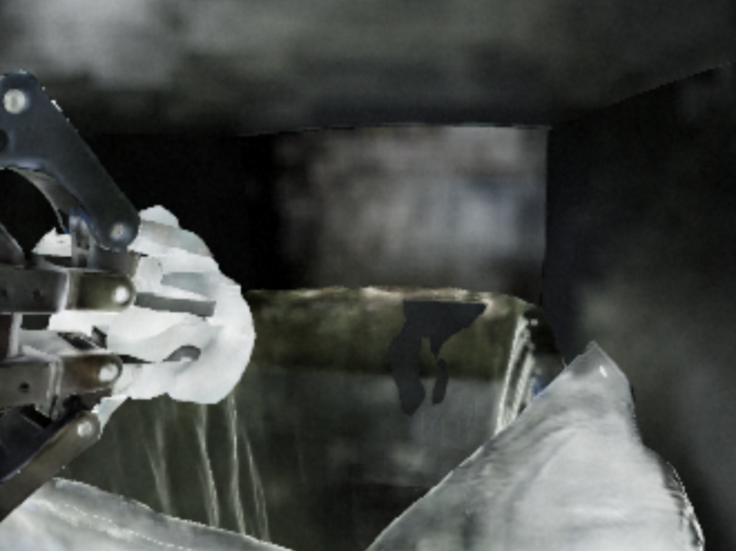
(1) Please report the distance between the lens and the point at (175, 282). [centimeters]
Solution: Approx. 17.8 cm
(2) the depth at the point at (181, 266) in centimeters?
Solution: Approx. 18.2 cm
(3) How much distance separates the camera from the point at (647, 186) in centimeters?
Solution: Approx. 26.2 cm
